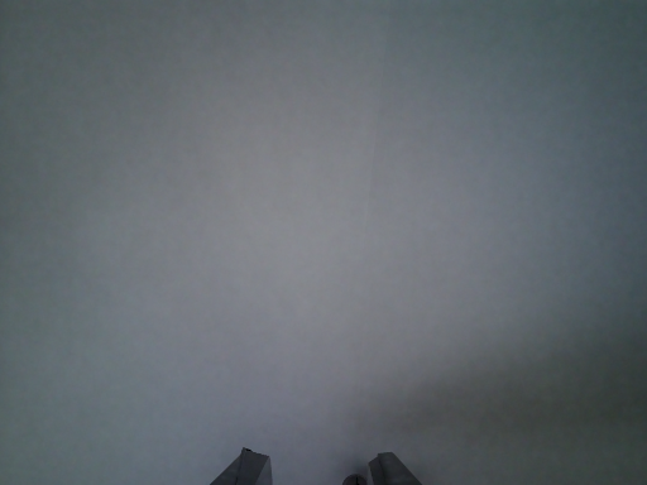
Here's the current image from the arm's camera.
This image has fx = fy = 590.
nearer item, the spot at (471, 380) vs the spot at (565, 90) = The spot at (565, 90)
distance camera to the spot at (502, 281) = 4 in
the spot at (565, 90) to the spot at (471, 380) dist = 2 in
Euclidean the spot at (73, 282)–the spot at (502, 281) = 3 in
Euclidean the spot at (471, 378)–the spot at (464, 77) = 2 in
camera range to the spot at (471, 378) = 4 in
